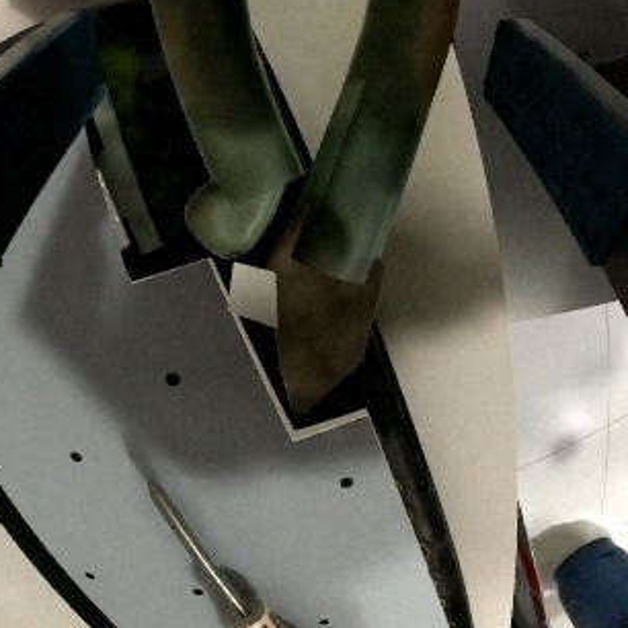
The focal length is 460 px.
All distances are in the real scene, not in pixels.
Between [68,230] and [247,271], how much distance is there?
0.250ft

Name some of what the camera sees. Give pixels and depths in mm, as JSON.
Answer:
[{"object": "green handled pliers", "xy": [331, 300], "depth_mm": 87}]

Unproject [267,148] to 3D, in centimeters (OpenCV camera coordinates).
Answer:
(-0.8, -2.9, 7.7)

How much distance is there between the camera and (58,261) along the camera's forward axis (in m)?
0.13

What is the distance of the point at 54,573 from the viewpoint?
0.18 m

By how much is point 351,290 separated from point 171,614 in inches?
7.63

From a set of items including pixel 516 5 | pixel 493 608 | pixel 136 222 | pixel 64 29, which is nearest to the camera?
pixel 64 29

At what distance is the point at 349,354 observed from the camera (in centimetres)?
9.1

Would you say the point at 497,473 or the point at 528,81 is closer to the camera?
the point at 528,81

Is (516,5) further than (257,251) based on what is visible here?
Yes

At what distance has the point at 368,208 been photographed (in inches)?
3.10

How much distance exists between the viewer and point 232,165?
0.08 metres

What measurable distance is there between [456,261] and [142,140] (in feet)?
0.38

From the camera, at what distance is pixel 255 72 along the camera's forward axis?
0.244 feet

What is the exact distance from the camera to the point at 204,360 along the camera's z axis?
0.459 feet

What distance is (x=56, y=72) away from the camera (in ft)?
0.20

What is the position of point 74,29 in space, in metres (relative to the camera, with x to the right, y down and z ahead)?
(-0.045, -0.050, 0.064)

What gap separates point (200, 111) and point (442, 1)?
5.0cm
